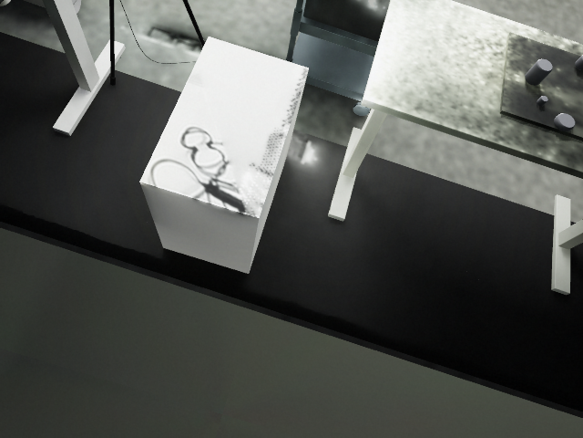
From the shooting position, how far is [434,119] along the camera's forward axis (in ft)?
4.112

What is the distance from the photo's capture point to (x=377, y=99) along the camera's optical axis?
1.255 m

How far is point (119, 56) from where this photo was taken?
2098mm

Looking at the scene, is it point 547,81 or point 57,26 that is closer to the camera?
point 547,81

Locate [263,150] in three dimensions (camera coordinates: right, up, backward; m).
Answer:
(-0.083, 0.206, -1.371)

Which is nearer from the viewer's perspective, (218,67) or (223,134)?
(223,134)

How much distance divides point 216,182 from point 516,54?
39.05 inches

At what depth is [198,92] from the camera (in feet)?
4.654

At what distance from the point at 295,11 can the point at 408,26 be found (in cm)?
52.2

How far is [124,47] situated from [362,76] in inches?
43.49

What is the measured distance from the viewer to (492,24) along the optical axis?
1.459 metres

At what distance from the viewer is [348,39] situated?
1.799m

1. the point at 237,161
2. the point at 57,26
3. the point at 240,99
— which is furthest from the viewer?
the point at 57,26

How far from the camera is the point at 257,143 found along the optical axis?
4.515 ft

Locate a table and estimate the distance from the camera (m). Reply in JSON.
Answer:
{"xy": [418, 64], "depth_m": 1.335}

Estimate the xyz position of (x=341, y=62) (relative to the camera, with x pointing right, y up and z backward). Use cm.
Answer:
(22.8, 71.7, -209.7)

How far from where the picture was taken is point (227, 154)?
1.347m

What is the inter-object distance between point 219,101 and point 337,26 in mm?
675

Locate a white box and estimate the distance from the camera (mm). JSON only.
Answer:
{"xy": [244, 144], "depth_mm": 1369}

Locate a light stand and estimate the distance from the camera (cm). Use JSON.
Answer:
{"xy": [111, 23], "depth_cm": 180.8}
